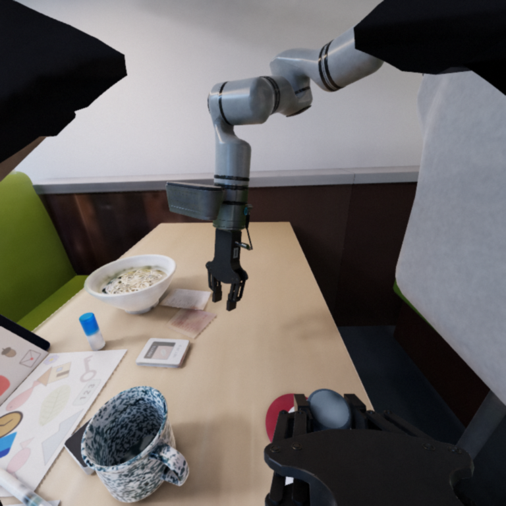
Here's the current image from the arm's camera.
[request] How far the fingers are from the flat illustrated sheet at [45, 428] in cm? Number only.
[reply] 43.3
